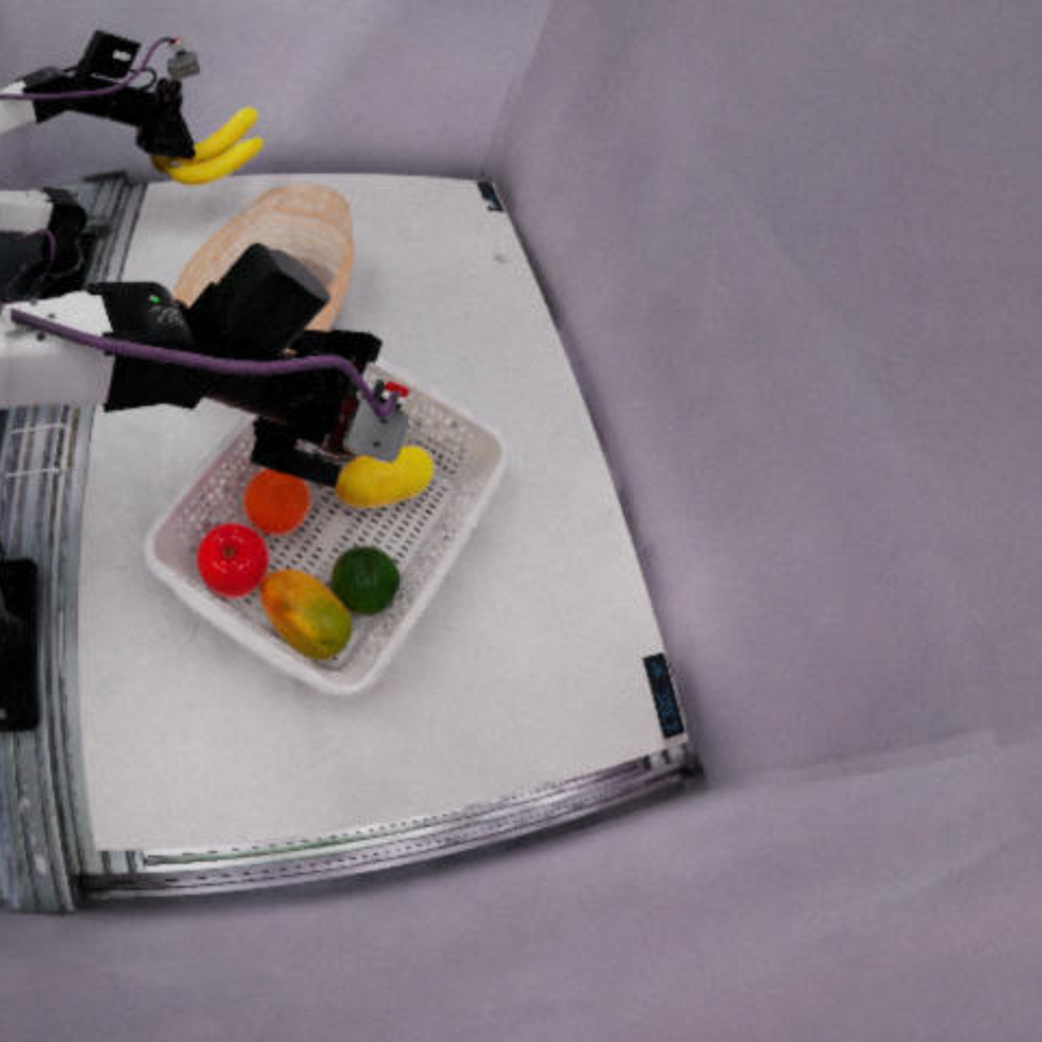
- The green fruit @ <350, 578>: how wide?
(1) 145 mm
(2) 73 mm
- (2)
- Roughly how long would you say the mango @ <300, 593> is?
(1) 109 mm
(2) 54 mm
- (1)
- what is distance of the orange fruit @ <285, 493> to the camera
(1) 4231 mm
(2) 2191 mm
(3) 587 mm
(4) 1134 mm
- (3)
